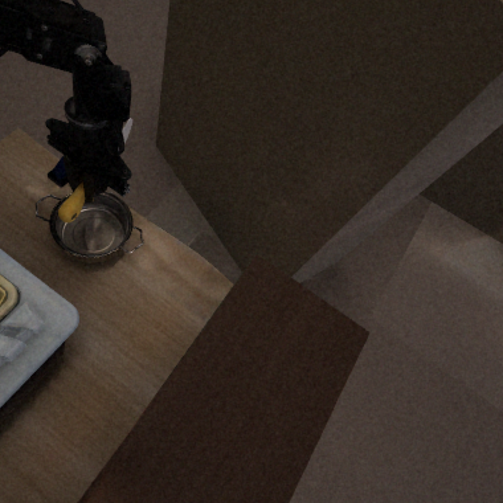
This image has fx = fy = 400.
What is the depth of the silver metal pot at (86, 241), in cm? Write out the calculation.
Physical span ~ 10.2 cm
Edge pixels: (50, 231), (133, 222)
Apparent span = sqrt((133 - 50)**2 + (231 - 222)**2) = 83 px
Distance = focal length * physical span / apparent span = 400 * 10.2 / 83 = 49.2 cm
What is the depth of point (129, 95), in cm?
34.2
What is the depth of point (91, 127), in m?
0.357
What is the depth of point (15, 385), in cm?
36.9
